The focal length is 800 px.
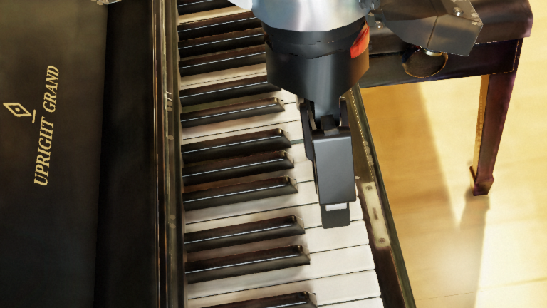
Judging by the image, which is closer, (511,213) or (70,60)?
(70,60)

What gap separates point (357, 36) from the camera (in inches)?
21.42

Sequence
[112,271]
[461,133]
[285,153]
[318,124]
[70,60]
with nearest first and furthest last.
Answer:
[112,271] < [318,124] < [70,60] < [285,153] < [461,133]

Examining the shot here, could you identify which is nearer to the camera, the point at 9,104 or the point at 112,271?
the point at 112,271

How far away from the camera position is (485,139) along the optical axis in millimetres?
1453

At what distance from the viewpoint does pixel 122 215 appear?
523mm

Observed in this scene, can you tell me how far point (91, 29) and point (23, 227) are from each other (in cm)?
21.5

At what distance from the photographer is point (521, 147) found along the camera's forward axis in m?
1.656

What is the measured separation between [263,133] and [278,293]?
15.4 cm

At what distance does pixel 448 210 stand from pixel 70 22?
108.1 cm

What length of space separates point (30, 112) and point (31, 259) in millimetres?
117

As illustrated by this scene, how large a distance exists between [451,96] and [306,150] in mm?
1243

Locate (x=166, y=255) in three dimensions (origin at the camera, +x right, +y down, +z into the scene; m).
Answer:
(-0.074, 0.070, 0.554)

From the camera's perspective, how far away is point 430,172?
1.633 meters

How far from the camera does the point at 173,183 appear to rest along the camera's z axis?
658mm

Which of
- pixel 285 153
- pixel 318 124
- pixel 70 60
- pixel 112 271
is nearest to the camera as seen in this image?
pixel 112 271

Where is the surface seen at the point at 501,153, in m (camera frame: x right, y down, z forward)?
(0.467, -0.001, 1.650)

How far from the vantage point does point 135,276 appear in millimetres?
489

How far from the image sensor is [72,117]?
22.42 inches

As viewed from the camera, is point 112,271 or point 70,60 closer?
point 112,271

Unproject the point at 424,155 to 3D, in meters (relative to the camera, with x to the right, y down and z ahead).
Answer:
(0.312, 0.004, 1.663)

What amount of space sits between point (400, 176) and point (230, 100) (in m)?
0.939

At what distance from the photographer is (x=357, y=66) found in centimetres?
56.4
